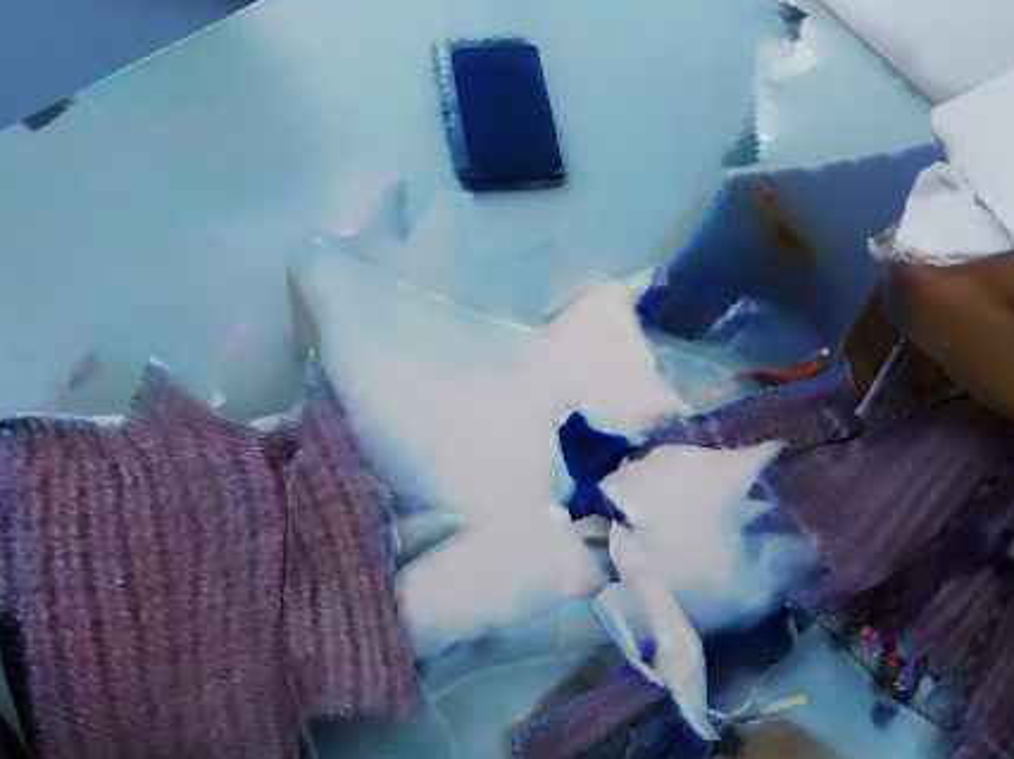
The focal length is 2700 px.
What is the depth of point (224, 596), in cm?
150.3
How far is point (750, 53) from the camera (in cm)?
195.1
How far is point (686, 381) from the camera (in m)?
1.707
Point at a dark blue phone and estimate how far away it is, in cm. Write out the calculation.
Position in the image: (503, 93)
Edges: (462, 122), (549, 107)
Size in pixels = √((549 − 462)² + (122 − 107)²) = 88 px
True size ≈ 6.3 cm
Distance = focal length × true size ÷ size in pixels = 2700 × 6.3 ÷ 88 = 193.3 cm
